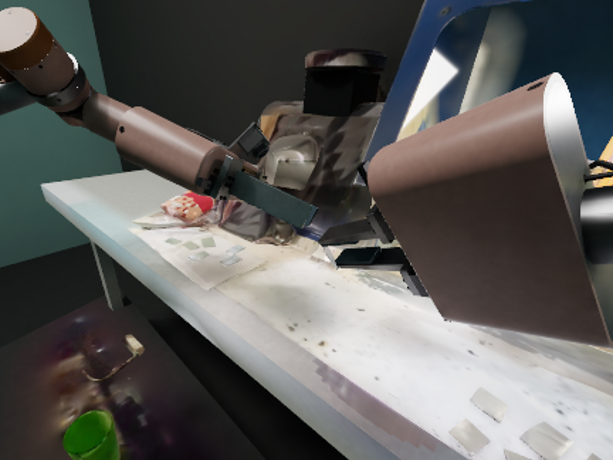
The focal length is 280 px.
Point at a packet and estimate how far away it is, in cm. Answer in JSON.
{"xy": [186, 203], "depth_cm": 56.3}
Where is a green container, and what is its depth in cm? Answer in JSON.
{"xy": [98, 436], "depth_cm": 63.2}
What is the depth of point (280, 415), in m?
1.001
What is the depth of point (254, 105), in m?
1.081
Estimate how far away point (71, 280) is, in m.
1.684
